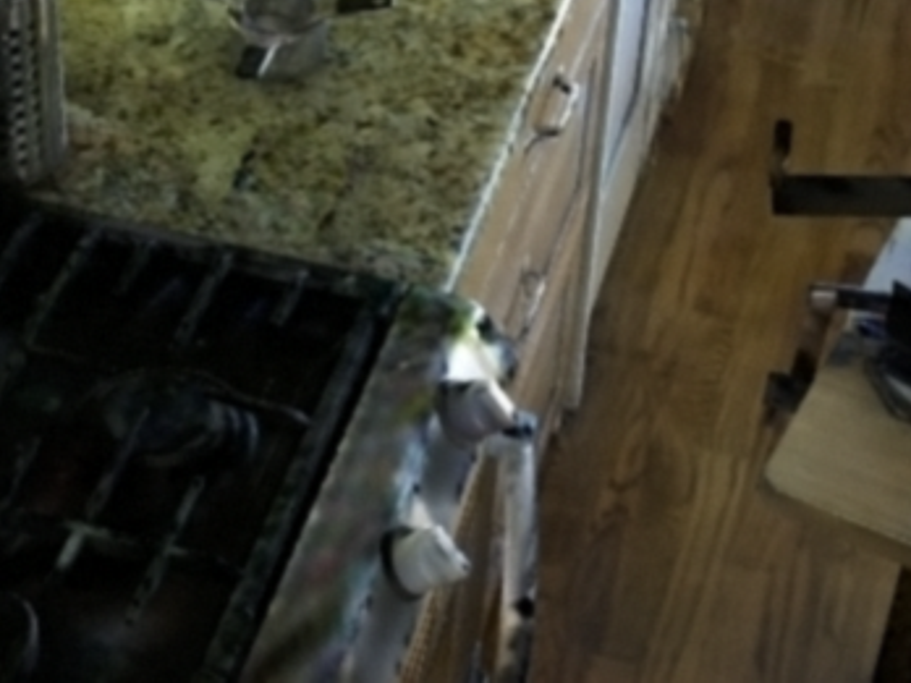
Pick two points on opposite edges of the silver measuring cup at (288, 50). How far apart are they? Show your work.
True size ≈ 7.8 cm
Endpoints: (230, 41), (324, 56)
Size in the image = √((324 - 230)² + (56 - 41)²) = 95 px
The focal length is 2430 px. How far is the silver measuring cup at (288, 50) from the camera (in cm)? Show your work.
Distance = focal length × true size / size in the image = 2430 × 7.8 / 95 = 199.5 cm
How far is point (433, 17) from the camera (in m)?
2.059
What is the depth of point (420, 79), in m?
1.991
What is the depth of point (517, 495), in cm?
173.5
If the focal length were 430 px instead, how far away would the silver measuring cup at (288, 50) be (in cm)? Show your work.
Distance = focal length × true size / size in the image = 430 × 7.8 / 95 = 35.3 cm
